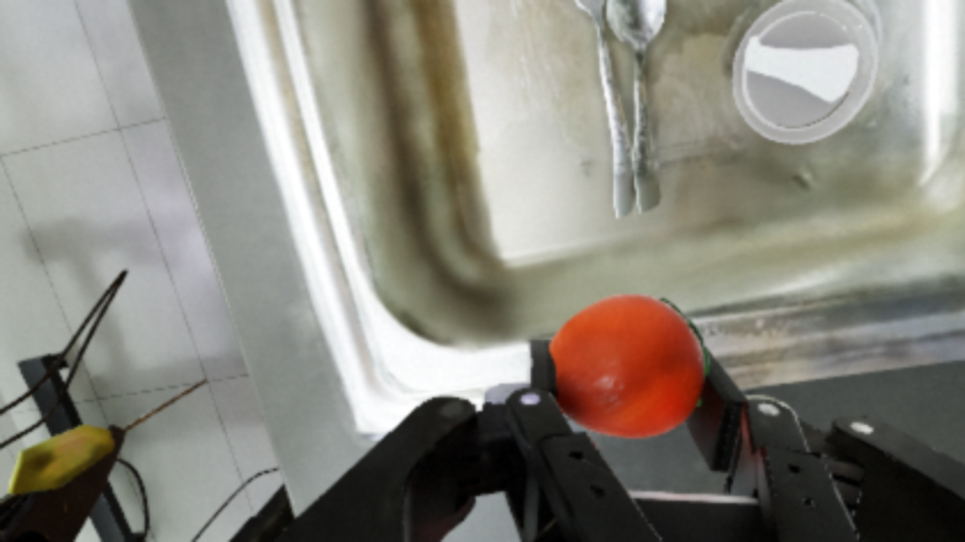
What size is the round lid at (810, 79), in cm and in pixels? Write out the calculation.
True span ≈ 8.8 cm
Edges: (774, 6), (836, 130)
Apparent span = sqrt((836 - 774)^2 + (130 - 6)^2) = 139 px
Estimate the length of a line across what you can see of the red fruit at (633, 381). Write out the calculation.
True span ≈ 4.1 cm
Edges: (619, 294), (643, 435)
Apparent span = sqrt((643 - 619)^2 + (435 - 294)^2) = 143 px
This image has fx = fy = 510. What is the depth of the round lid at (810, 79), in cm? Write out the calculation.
Depth = focal length * true span / apparent span = 510 * 8.8 / 139 = 32.3 cm
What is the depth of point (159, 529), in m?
1.355
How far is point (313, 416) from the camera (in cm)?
27.7
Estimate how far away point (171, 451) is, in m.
1.295
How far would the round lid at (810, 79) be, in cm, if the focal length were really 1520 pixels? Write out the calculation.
Depth = focal length * true span / apparent span = 1520 * 8.8 / 139 = 96.2 cm
